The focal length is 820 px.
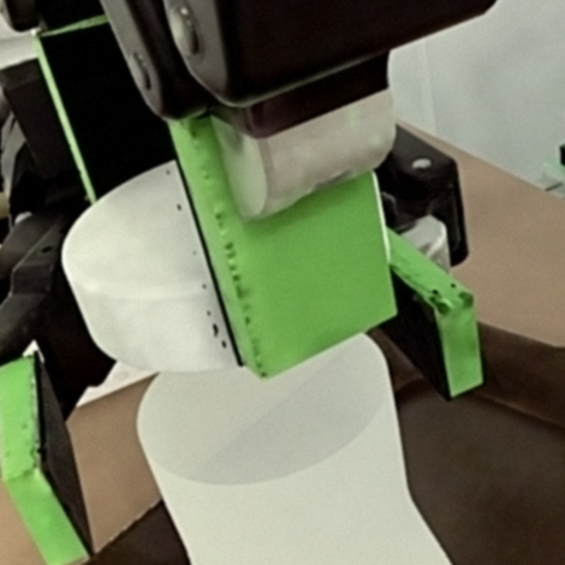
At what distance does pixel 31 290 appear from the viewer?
7.21 inches

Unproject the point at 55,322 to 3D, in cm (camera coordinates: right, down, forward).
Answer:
(-5.0, 0.9, 18.2)

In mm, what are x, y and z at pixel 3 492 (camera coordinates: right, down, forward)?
(-139, 104, 408)

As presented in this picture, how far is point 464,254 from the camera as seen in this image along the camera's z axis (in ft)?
0.666

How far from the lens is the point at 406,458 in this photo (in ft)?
1.183

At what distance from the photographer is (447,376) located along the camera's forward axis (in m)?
0.157

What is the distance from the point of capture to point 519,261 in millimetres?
483

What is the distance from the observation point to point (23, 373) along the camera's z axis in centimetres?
16.1

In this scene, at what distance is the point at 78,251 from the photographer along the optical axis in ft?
0.425

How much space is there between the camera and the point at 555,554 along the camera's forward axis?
301 millimetres

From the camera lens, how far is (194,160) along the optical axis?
0.304 ft

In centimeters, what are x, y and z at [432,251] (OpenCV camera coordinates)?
(3.2, -0.6, 17.5)

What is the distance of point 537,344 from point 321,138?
311 millimetres
